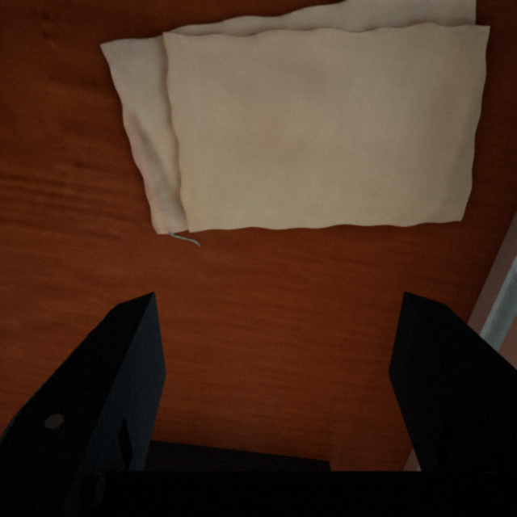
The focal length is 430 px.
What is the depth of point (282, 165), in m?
0.15
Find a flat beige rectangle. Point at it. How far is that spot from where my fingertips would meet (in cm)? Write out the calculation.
Where the fingertips would meet: at (278, 334), depth ≈ 10.2 cm
Flat beige rectangle: at (338, 133), depth ≈ 14.7 cm
Ahead = object depth − fingertip depth = 14.7 − 10.2 = 4.5 cm
Right of the fingertips ≈ 2.3 cm
Down from the fingertips ≈ -6.1 cm
Distance = √(ahead² + right² + down²) = √(4.5² + 2.3² + (-6.1)²) = 7.9 cm
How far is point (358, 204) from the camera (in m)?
0.16
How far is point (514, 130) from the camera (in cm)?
15.0
